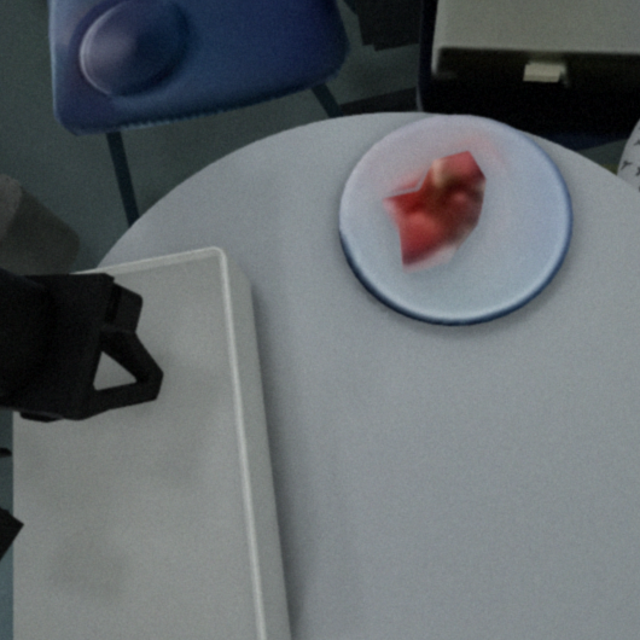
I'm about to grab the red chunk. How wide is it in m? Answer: About 0.06 m.
